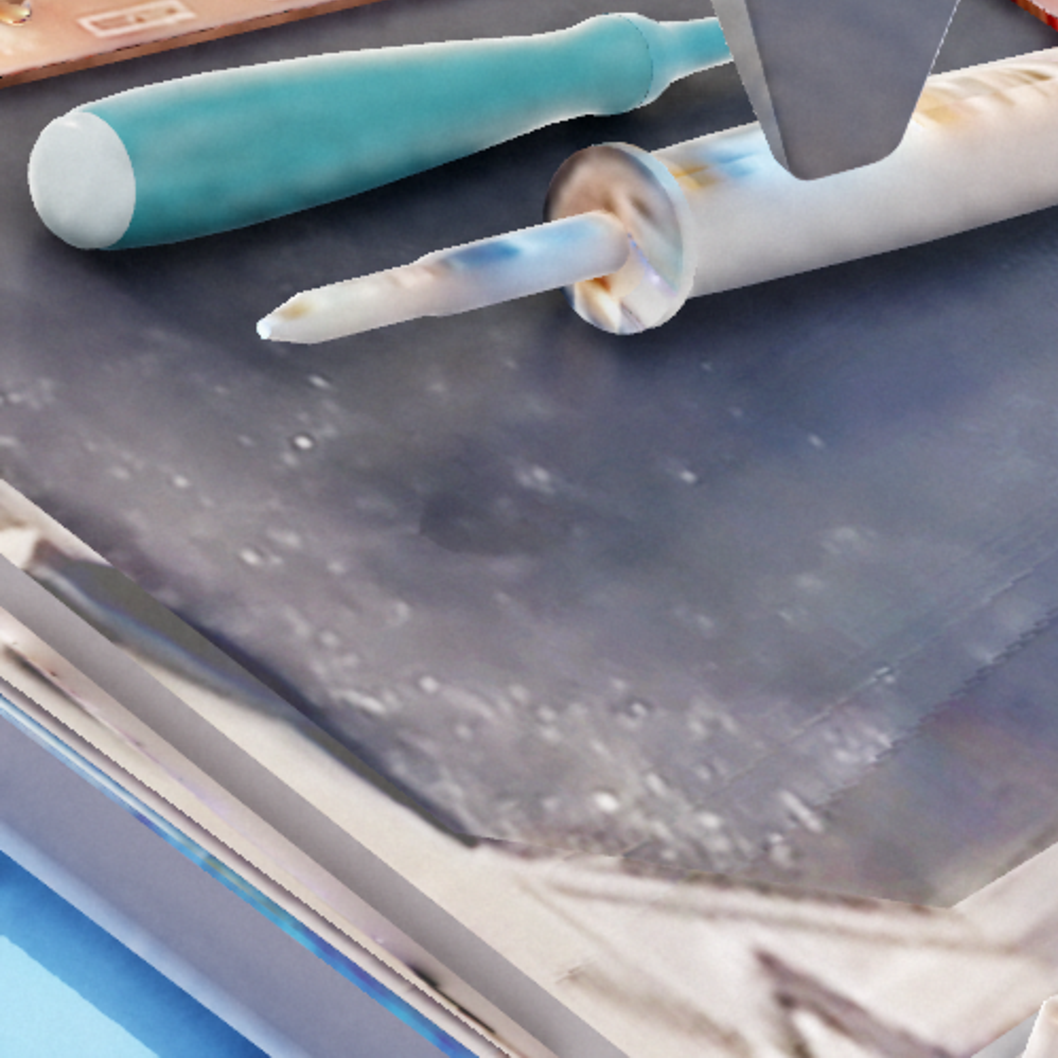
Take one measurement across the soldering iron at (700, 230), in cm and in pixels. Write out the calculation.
Real size: about 1.6 cm
Edges: (679, 144), (716, 292)
Size in the image = sqrt((716 - 679)^2 + (292 - 144)^2) = 153 px
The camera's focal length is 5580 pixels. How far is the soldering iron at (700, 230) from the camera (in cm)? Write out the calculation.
Depth = focal length * real size / size in the image = 5580 * 1.6 / 153 = 58.4 cm
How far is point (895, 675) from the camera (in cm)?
53.9
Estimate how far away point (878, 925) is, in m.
0.50
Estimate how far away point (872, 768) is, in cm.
52.4
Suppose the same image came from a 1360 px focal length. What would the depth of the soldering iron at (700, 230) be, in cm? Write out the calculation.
Depth = focal length * real size / size in the image = 1360 * 1.6 / 153 = 14.2 cm
